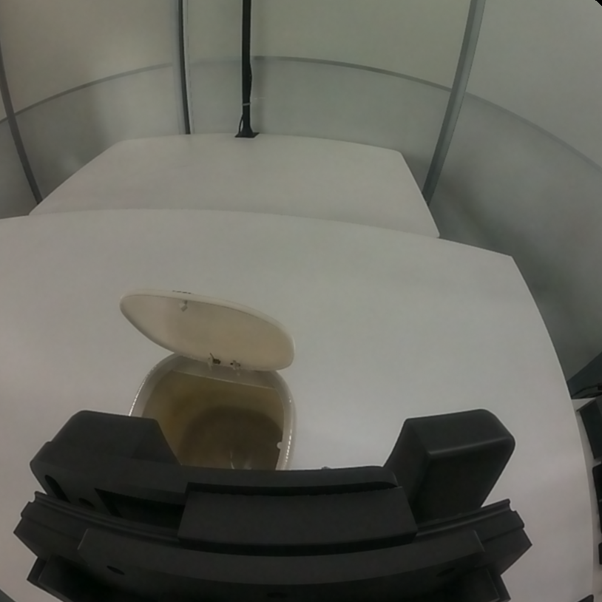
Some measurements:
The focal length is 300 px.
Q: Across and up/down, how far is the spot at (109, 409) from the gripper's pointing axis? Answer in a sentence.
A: The in-plane displacement from the gripper axis to the spot at (109, 409) amounts to 238mm left and 101mm down.
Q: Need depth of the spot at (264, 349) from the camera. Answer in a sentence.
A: As far as I can tell, the spot at (264, 349) is 198mm from the camera.
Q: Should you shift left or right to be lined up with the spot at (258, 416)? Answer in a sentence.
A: From the hand's current position, the spot at (258, 416) is to the left.
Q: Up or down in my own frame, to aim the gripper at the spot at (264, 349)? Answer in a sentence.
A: In the end effector's frame, the vertical direction toward the spot at (264, 349) is up.
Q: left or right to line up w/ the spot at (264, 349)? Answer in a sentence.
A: For alignment with the spot at (264, 349), the direction of travel is left.
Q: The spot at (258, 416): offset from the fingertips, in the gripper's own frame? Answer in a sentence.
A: Measured from the fingertips in the end effector's frame, the spot at (258, 416) lies 35mm left, 99mm down and 174mm forward.
